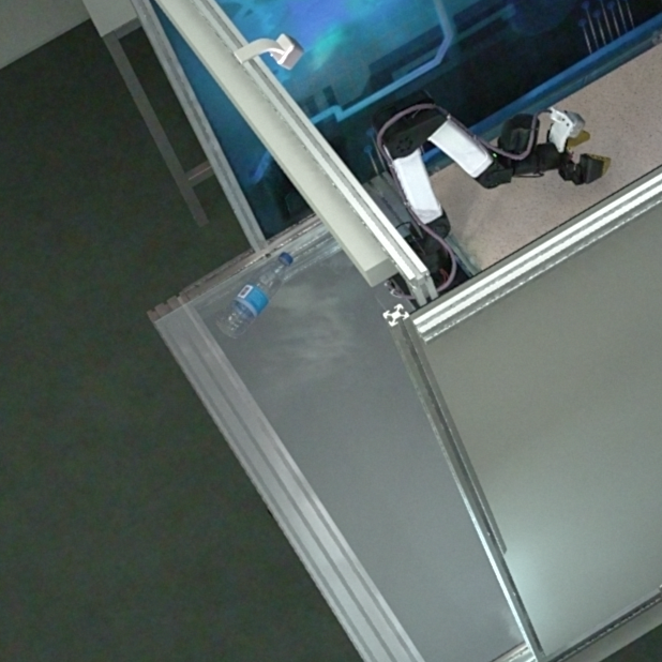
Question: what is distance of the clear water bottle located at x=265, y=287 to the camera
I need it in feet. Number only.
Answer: 14.8

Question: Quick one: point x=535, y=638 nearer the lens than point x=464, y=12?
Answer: yes

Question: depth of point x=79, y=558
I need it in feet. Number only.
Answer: 17.3

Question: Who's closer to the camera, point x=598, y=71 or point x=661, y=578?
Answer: point x=661, y=578

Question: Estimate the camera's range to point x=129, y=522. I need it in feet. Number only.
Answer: 17.4

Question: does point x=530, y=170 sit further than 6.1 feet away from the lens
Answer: yes

